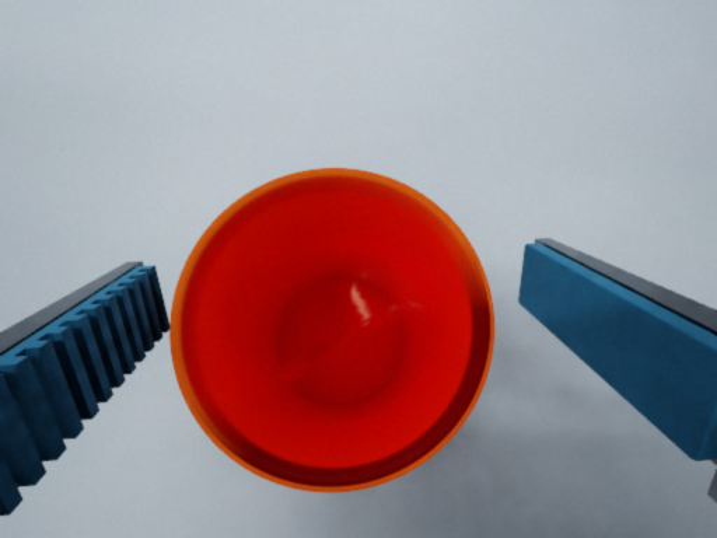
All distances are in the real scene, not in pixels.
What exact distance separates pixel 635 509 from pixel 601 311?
13.0cm

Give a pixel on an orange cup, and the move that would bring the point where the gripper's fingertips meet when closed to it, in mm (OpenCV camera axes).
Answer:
(335, 268), offset (-6, -4, 55)

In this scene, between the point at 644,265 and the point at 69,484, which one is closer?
the point at 69,484

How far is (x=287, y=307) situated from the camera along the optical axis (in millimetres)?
150

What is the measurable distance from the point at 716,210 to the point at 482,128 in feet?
0.385

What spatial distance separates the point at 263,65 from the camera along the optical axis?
189mm

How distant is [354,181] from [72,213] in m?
0.148

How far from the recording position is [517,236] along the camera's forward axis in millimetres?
167

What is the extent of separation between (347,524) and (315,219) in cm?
11.3

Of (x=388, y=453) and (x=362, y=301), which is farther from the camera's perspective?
(x=362, y=301)

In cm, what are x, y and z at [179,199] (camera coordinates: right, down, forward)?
(-8.2, -3.2, 16.7)

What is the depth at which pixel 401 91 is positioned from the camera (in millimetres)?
187

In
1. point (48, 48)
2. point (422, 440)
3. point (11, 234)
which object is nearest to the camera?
point (422, 440)

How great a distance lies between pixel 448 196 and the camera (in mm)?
172

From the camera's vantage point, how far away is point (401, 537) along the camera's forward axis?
0.439 ft

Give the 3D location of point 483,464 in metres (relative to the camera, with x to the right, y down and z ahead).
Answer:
(0.049, 0.076, 0.141)

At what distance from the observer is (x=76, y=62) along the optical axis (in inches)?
7.30

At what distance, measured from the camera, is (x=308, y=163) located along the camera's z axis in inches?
6.85
